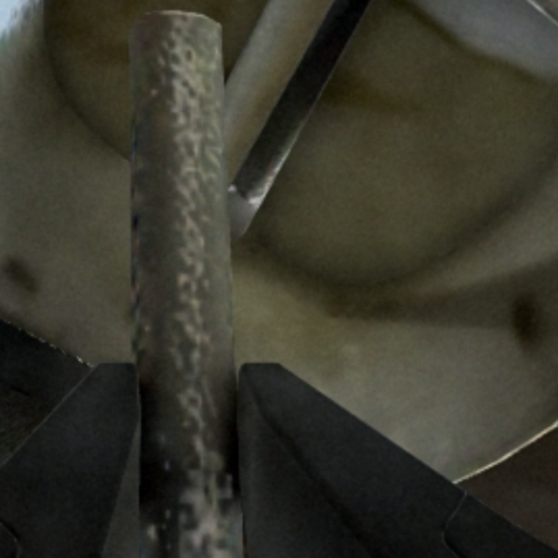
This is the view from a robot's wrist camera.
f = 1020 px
Question: From this vantage point, how far off is point (196, 374)? In millimeters, please.
Answer: 110

Question: Depth of point (503, 335) from the viewer? In millimeters, please.
Answer: 196

Question: I'd like the distance from the camera to point (332, 254). In millimeters, please.
Answer: 240

Question: Tell me how far into the scene point (440, 542) sits, measured from the camera. In millimeters, please.
Answer: 72

Question: Depth-wise, point (525, 144) or point (220, 428): which comes first?
Answer: point (220, 428)

Question: how far away is point (196, 374) from point (220, 428)
In millimeters, please.
Answer: 6

Question: Depth estimate for point (177, 86), please. In millimeters, please.
Answer: 119

Question: How far is point (332, 254) away from point (440, 542)? In millimeters, please.
Answer: 169

